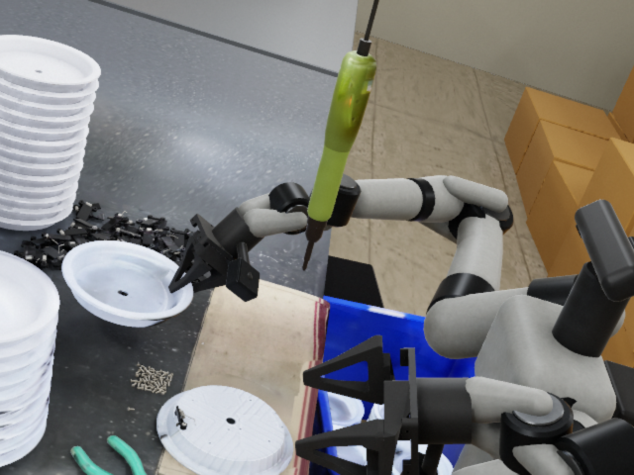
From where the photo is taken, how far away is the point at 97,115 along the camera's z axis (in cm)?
201.4

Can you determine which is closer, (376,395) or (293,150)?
(376,395)

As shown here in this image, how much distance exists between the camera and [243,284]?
4.152 ft

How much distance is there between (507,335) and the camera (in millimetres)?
1138

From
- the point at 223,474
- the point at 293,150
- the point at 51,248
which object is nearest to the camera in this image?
the point at 223,474

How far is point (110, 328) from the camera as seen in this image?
1.387m

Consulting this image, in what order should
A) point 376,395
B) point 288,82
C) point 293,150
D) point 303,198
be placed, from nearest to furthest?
point 376,395, point 303,198, point 293,150, point 288,82

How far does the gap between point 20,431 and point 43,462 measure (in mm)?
75

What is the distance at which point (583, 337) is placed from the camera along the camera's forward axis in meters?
1.094

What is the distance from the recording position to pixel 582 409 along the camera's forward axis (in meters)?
1.052

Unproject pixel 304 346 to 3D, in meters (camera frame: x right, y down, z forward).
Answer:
(-0.018, 0.163, 1.484)

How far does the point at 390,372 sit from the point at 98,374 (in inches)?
20.03

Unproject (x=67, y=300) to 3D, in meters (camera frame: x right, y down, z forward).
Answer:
(-0.355, 0.090, 1.415)

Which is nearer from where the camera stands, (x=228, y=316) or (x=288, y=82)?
(x=228, y=316)

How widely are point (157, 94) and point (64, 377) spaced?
3.505 ft

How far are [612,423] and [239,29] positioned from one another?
2.221 meters

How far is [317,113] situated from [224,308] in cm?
99.8

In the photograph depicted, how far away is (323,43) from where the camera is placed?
2966 millimetres

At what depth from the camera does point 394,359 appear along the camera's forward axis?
95.75 inches

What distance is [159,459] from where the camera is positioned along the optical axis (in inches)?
46.64

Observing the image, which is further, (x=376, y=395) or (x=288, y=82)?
(x=288, y=82)

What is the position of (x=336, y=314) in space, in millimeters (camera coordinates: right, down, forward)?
(46, 181, 2356)

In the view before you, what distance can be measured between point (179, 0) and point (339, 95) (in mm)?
1860
